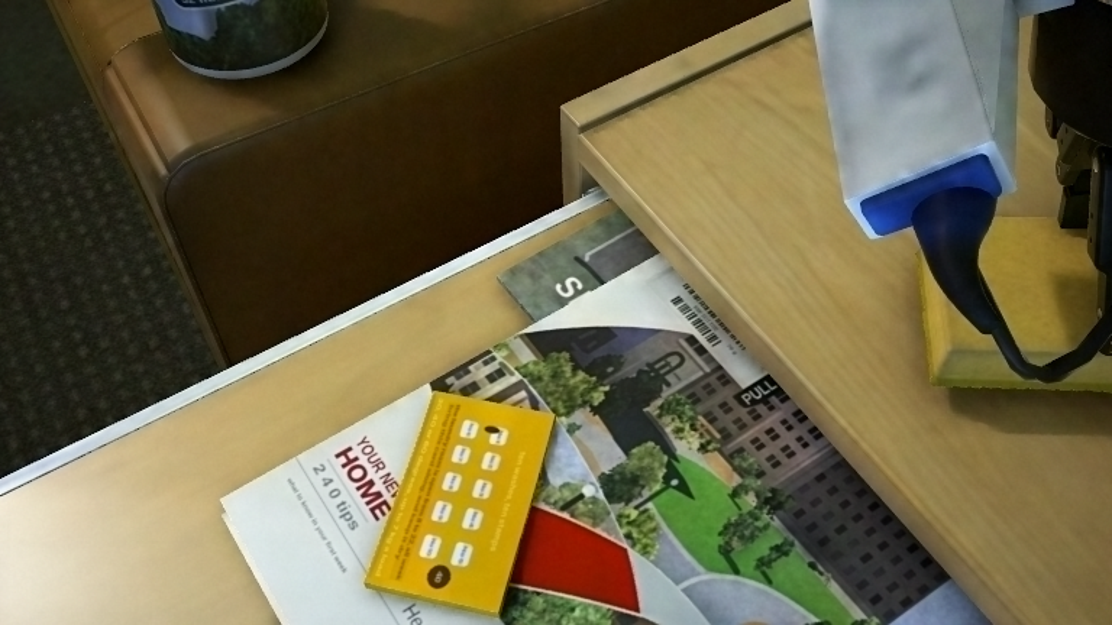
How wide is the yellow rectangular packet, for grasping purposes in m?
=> 0.052
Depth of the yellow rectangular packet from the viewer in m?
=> 0.451
